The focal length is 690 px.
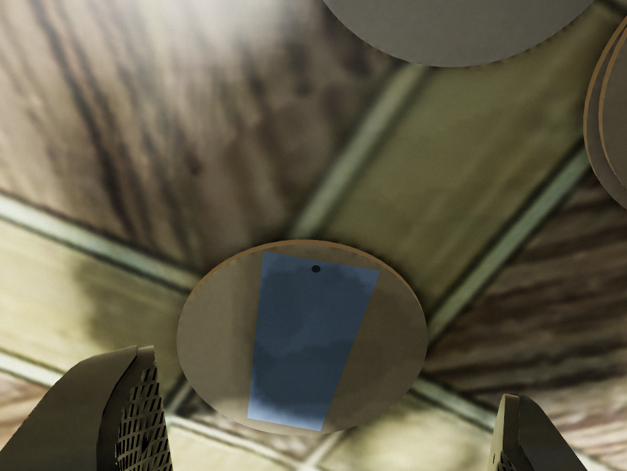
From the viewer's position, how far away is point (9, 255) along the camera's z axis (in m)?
0.137

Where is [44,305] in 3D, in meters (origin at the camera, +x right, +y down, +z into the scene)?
(-0.056, 0.015, 0.144)

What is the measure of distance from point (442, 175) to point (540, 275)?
33 mm

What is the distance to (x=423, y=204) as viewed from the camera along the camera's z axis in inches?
5.24

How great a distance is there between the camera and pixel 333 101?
122 millimetres

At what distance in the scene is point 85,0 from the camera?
11.1cm

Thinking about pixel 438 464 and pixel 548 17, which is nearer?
pixel 548 17

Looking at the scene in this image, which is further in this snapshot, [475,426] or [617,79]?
[475,426]

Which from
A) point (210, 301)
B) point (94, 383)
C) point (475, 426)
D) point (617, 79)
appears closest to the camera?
point (94, 383)

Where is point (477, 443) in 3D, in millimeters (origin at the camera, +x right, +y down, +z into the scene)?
(40, 51, 170)

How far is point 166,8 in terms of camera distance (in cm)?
11.2

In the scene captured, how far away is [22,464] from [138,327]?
66mm

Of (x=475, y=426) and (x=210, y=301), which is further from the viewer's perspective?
(x=475, y=426)

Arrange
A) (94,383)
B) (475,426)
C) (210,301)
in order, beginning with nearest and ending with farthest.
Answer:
(94,383)
(210,301)
(475,426)

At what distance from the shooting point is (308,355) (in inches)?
5.88

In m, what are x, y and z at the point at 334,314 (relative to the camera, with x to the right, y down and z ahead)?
(0.004, 0.016, 0.143)

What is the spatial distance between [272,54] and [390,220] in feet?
0.130

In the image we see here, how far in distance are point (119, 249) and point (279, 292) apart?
33mm

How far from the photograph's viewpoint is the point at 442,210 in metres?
0.134

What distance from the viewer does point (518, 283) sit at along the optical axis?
0.472 feet

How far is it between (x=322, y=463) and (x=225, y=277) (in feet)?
0.204

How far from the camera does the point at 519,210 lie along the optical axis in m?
0.134
